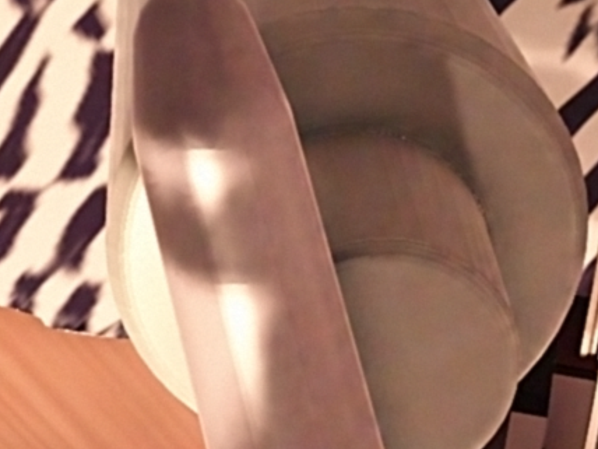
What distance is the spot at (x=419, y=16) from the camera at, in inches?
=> 7.7 in
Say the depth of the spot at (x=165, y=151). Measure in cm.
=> 13.6 cm
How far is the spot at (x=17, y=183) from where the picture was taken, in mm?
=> 432 mm
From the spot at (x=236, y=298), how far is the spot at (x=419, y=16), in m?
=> 0.068 m
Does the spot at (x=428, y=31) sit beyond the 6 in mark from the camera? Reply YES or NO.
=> YES
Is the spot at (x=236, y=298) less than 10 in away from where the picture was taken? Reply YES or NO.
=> YES
